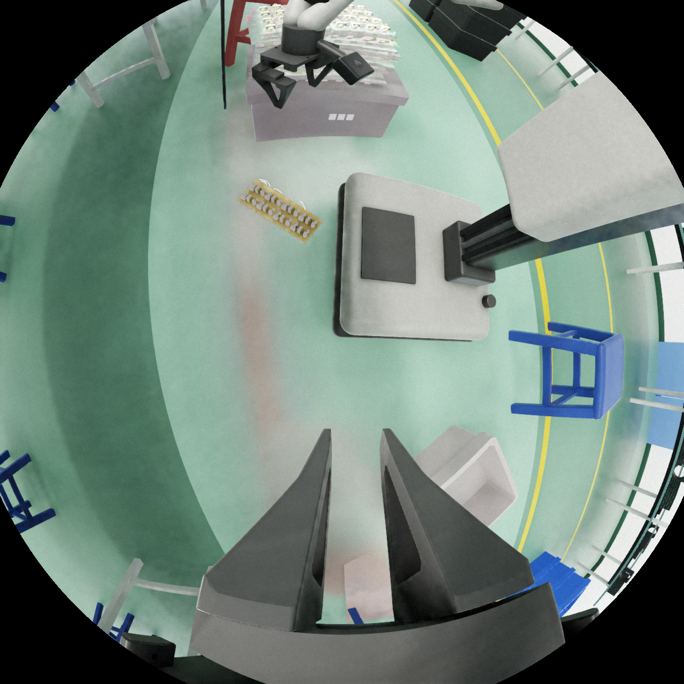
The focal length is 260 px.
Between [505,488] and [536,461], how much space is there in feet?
1.64

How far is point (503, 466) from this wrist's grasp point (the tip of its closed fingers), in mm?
914

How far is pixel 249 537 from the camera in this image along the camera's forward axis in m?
0.04

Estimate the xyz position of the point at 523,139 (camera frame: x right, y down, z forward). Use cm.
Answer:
(25.6, -28.7, 21.9)

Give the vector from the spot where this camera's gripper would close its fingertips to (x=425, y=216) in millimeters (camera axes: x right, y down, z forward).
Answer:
(232, -397, 546)

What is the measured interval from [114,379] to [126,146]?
100.4 centimetres

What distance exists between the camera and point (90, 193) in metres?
0.59

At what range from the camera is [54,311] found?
0.58m

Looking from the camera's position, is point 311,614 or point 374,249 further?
point 374,249

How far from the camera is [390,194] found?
62.8cm

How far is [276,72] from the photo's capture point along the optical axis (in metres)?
0.20

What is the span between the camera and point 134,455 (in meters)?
0.68

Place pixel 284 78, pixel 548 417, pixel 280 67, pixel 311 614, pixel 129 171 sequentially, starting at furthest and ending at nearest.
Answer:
pixel 548 417 → pixel 129 171 → pixel 280 67 → pixel 284 78 → pixel 311 614

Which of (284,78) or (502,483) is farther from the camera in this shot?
(502,483)

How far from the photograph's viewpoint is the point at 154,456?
697 mm

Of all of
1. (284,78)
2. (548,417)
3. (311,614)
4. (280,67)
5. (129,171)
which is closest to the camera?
(311,614)

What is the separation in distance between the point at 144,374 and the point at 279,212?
0.71 m

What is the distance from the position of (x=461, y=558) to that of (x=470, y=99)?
6.339 feet

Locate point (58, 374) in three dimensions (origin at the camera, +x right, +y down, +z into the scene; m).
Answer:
(-1.168, 0.135, 0.592)

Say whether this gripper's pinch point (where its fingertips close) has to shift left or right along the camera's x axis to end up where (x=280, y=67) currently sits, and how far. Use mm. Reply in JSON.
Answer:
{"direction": "left", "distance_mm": 188}

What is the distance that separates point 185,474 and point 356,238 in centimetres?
95.5

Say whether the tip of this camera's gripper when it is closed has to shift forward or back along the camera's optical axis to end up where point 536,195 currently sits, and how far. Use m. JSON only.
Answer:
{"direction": "forward", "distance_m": 0.125}

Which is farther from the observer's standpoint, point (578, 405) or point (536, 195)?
point (578, 405)

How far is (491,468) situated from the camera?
81.3cm

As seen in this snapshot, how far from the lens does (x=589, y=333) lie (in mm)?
756

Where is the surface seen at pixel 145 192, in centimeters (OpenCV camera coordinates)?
(-74.1, -56.6, 65.9)

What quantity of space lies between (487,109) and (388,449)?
196.3 cm
